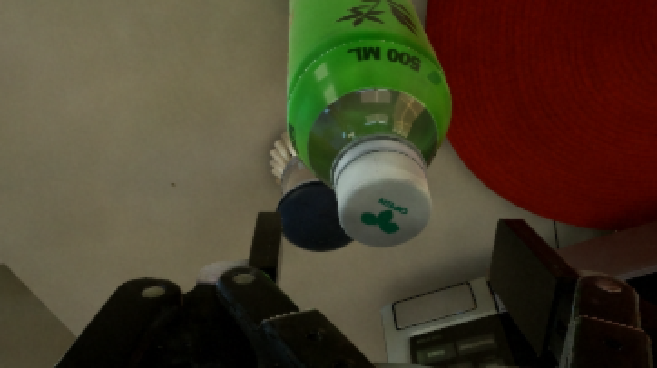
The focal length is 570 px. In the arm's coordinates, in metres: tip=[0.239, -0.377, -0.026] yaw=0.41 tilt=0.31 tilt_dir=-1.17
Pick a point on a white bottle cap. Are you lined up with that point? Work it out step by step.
White bottle cap: pixel (382, 191)
Going straight down, the gripper lands at: (381, 218)
Error right in the image ≈ -0.002 m
Error up in the image ≈ 0.012 m
Image right, in the arm's axes = (cos(yaw), sin(yaw)) = (cos(0.41), sin(0.41)) = (0.917, 0.399)
Image up, in the arm's axes = (-sin(yaw), cos(yaw)) = (-0.399, 0.917)
Move = error right × image right + error up × image up = -0.002 × (0.917, 0.399) + 0.012 × (-0.399, 0.917) = (-0.007, 0.010) m
Goal = tip + move = (0.239, -0.377) + (-0.007, 0.010) = (0.232, -0.367) m
Distance to move = √((-0.007)² + 0.010²) = 0.012 m
Lined up (within 0.02 m)? 0.012 < 0.02, so yes
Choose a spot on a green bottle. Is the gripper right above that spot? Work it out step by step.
Green bottle: pixel (367, 51)
Going straight down, the gripper lands at: (381, 218)
Error right in the image ≈ -0.003 m
Error up in the image ≈ 0.033 m
Image right, in the arm's axes = (cos(yaw), sin(yaw)) = (cos(0.41), sin(0.41)) = (0.917, 0.399)
Image up, in the arm's axes = (-sin(yaw), cos(yaw)) = (-0.399, 0.917)
Move = error right × image right + error up × image up = -0.003 × (0.917, 0.399) + 0.033 × (-0.399, 0.917) = (-0.016, 0.029) m
Goal = tip + move = (0.239, -0.377) + (-0.016, 0.029) = (0.223, -0.348) m
Distance to move = √((-0.016)² + 0.029²) = 0.033 m
Lined up (within 0.02 m)? 0.033 ≥ 0.02, so no
